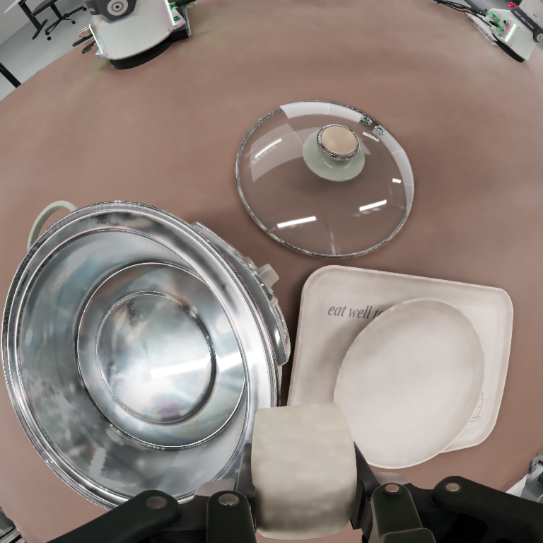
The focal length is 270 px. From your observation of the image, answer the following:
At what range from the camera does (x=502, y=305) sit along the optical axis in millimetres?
269

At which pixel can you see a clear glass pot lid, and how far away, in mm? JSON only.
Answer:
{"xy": [355, 180], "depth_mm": 266}

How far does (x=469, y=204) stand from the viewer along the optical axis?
29.6 centimetres

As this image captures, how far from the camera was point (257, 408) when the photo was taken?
0.463 ft

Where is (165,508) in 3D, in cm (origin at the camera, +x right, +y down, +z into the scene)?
(-2.8, 6.3, 4.6)

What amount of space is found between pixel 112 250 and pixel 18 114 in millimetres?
610

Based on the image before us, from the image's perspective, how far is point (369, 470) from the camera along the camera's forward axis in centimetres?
7.0

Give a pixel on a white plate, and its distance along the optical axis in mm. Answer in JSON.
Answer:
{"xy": [406, 376], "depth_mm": 258}

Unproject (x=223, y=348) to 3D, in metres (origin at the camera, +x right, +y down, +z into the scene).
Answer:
(-0.042, 0.069, 0.227)

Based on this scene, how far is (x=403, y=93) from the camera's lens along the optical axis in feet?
1.07

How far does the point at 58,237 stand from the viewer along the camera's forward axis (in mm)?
158

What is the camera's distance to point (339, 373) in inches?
9.33

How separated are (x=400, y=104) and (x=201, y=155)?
310 mm

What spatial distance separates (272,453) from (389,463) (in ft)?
0.84

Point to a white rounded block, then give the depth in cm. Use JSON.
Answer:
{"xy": [323, 498], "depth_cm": 6.1}

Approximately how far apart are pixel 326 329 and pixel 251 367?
0.14 m

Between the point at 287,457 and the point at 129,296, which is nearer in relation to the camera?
the point at 287,457

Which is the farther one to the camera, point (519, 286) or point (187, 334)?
point (519, 286)

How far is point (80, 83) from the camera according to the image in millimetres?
348

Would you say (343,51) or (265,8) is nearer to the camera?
(343,51)
